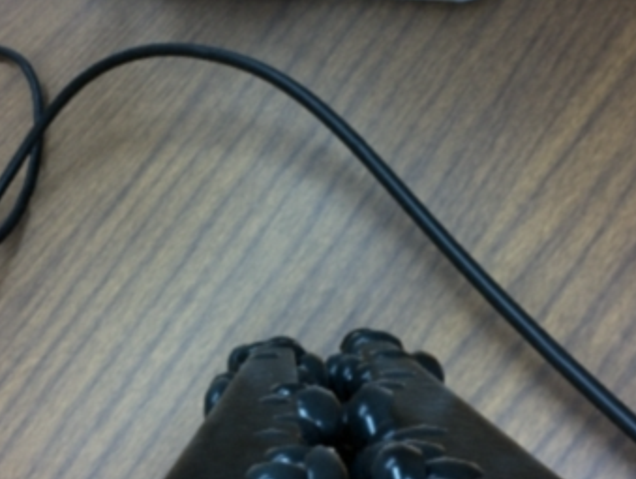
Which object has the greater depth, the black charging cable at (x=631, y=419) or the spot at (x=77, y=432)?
The spot at (x=77, y=432)
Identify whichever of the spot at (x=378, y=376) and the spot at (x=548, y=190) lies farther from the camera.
The spot at (x=548, y=190)
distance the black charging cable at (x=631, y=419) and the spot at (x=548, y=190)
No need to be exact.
Approximately 8 cm
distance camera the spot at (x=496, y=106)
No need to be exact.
Approximately 26 cm
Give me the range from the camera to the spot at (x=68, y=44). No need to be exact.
Approximately 36 cm
